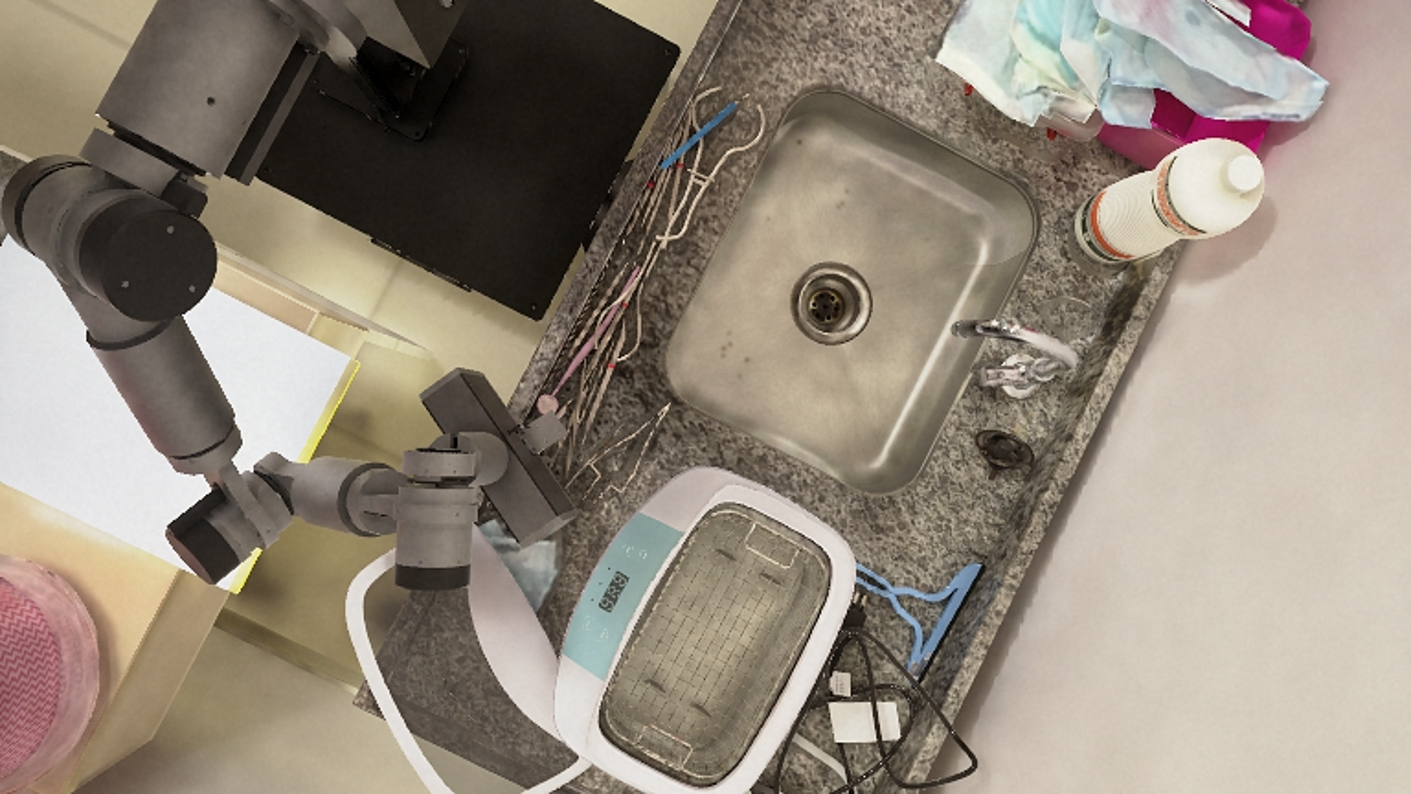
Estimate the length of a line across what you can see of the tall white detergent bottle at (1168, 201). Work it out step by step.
Real size: about 6.9 cm
Edge pixels: (1153, 171), (1187, 238)
Size in the image = sqrt((1187 - 1153)^2 + (238 - 171)^2) = 75 px
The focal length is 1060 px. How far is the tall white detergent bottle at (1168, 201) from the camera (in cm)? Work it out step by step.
Depth = focal length * real size / size in the image = 1060 * 6.9 / 75 = 97.5 cm
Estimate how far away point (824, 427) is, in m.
1.246
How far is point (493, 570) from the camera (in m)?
1.070
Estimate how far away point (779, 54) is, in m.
1.132
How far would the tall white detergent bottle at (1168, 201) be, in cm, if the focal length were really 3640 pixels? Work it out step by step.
Depth = focal length * real size / size in the image = 3640 * 6.9 / 75 = 334.9 cm
